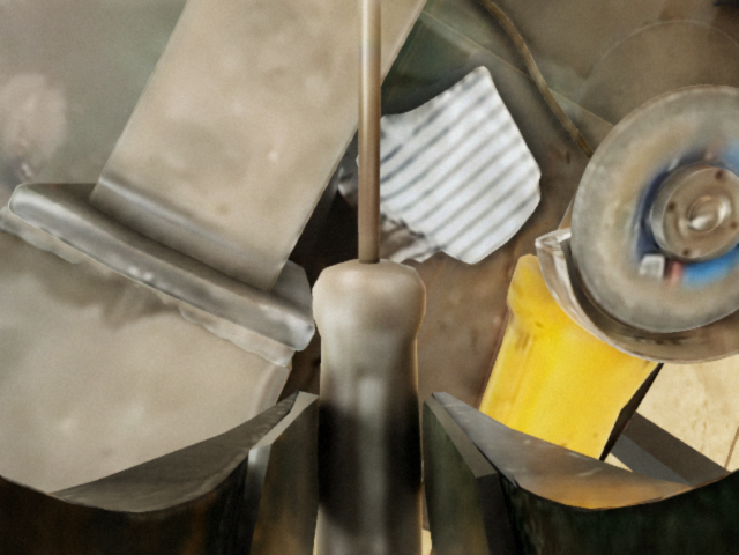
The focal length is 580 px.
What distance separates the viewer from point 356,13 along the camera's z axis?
0.569 feet

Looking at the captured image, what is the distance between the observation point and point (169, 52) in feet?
0.555

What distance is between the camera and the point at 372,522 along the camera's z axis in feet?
0.339

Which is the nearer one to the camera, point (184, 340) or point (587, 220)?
point (184, 340)

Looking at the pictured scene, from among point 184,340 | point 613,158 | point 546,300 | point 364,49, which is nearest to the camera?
point 364,49

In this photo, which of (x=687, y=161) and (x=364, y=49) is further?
(x=687, y=161)

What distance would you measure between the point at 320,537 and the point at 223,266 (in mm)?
95

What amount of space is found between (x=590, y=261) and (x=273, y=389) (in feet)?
0.438

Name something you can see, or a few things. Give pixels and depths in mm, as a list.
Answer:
- thin curved brown rod (530, 61): 296 mm

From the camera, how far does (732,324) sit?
25.1 centimetres

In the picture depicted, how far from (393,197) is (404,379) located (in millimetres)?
198

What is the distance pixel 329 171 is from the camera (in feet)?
0.594

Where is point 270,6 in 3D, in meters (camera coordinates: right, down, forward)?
(-0.029, -0.080, 0.170)

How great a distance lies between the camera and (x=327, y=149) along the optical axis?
180mm

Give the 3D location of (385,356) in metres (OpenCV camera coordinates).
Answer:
(0.003, 0.014, 0.099)

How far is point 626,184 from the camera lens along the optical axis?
21.7 cm

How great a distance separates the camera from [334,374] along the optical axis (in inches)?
4.00

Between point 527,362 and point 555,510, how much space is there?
0.239 meters
